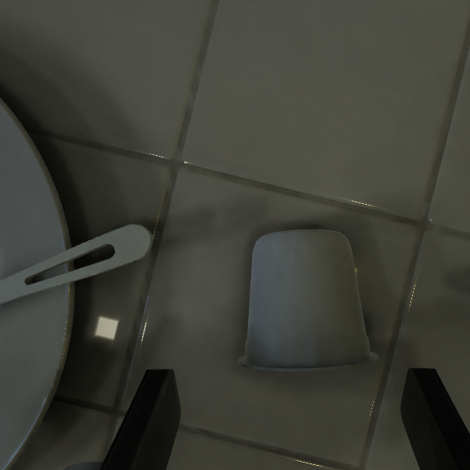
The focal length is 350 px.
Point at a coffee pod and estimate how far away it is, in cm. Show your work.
Location: (313, 264)
Edges: (308, 229), (308, 371)
Apparent size = 371 - 229 = 142 px
True size ≈ 4.5 cm
Depth = focal length * true size / apparent size = 350 * 4.5 / 142 = 11.1 cm
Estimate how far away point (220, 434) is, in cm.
15.4
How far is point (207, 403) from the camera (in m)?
0.15
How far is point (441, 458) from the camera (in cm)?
8.6
